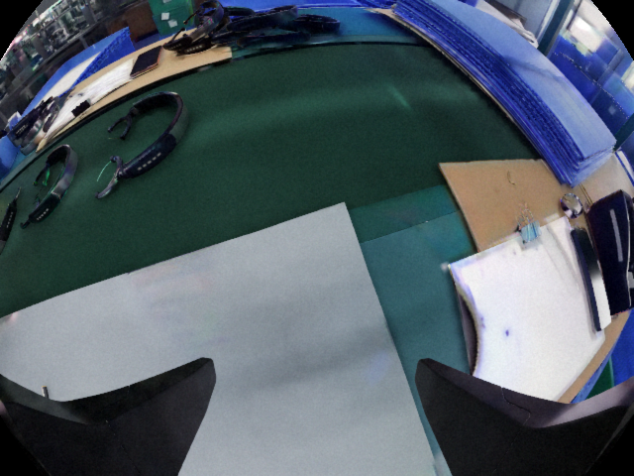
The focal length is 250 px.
Tell me the distance from the camera to the black headband at (x=141, y=163).
A. 0.17m B. 0.27m
B
Based on this photo, what's the distance between pixel (x=208, y=63) and the white notepad at (x=505, y=338)?
A. 0.13m B. 0.29m C. 0.64m D. 1.41m
C
Is pixel (x=489, y=138) nearer the camera than the white notepad at (x=505, y=338), or is it the reverse?
A. pixel (x=489, y=138) B. the white notepad at (x=505, y=338)
B
